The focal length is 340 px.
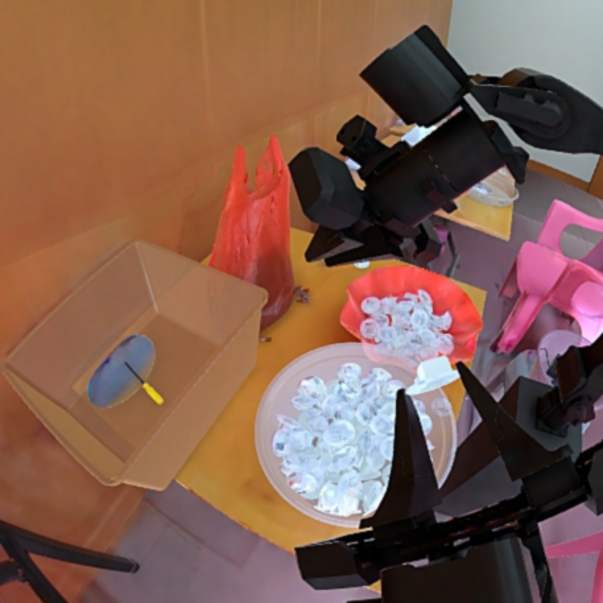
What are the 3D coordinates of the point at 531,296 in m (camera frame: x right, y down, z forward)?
(0.728, -0.019, 0.916)

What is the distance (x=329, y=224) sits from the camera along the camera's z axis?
0.241 meters

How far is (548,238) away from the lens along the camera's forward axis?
3.534ft

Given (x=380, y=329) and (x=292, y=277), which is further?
(x=292, y=277)

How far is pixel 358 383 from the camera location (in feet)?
1.457

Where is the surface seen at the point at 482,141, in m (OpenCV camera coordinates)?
(0.129, -0.118, 0.205)

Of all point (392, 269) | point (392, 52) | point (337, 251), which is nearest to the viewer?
point (392, 52)

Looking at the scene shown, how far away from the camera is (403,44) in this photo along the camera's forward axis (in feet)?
0.587

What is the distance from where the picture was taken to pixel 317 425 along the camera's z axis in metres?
0.404

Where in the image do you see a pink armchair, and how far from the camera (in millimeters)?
[535, 279], 963 millimeters

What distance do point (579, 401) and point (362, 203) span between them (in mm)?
395

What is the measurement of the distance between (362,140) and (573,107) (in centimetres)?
17.6

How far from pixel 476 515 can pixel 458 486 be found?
0.598m

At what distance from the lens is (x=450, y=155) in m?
0.221

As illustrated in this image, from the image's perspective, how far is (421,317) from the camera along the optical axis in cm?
55.6

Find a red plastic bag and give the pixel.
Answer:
(246, 223)

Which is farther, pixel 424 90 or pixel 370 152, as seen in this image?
pixel 370 152

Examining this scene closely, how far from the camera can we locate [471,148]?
0.211m

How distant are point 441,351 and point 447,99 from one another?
1.322 ft

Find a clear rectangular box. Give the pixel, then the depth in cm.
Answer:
[103,312], 51.5 cm
